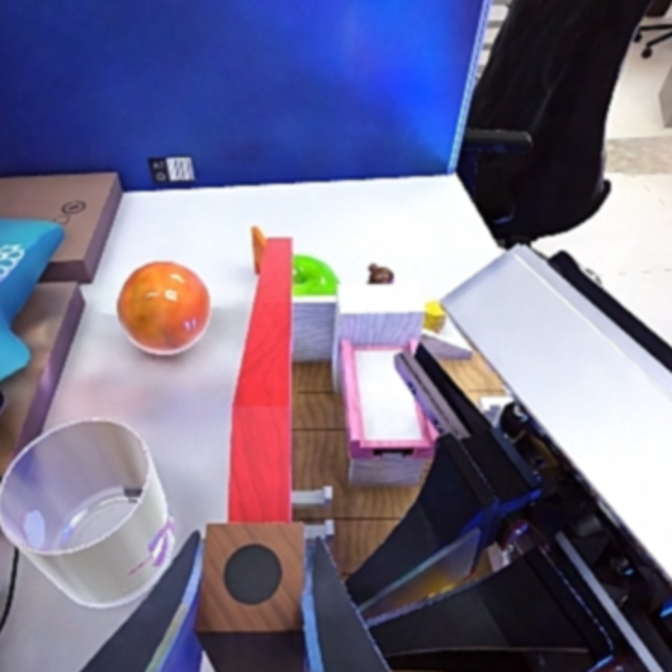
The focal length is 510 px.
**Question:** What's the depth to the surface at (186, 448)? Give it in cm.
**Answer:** About 38.0 cm.

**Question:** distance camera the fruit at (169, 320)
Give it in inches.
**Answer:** About 15.5 in.

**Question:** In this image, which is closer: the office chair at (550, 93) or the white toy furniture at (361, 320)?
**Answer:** The white toy furniture.

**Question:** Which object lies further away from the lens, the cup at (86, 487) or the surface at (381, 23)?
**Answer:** The surface at (381, 23).

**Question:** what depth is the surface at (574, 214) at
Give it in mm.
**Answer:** About 1152 mm.

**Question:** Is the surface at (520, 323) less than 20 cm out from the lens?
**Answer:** Yes.

